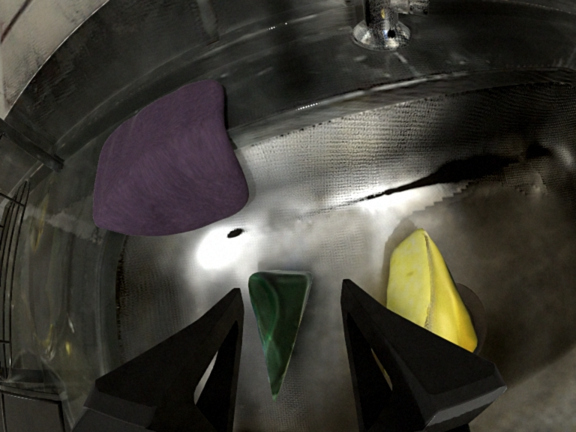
(1) How far into the scene is the dish rack located at [38, 372], counting from the camera? Report lengths in centimeters.
Solution: ~14.5 cm.
(2) Identify whichever of the spot at [194, 322] and the spot at [425, 93] lies farther from the camera.
Solution: The spot at [425, 93].
(3) More than 10 cm between the camera and the purple cloth located at [171, 192]? Reply YES or NO.
Solution: YES.
(4) Can you tell how far the spot at [140, 256] is from the camera? Report lengths in centimeters.
Solution: ~21.4 cm.
(5) Given the spot at [348, 419] and the spot at [360, 422], return the one farther from the camera.
Solution: The spot at [348, 419].
(6) At what distance from the camera does the spot at [458, 311] appear? Report lengths in centimeters.
Solution: ~17.5 cm.
(7) What is the distance between the camera and the spot at [530, 238]? Report lengths in centimeters.
Solution: ~18.9 cm.
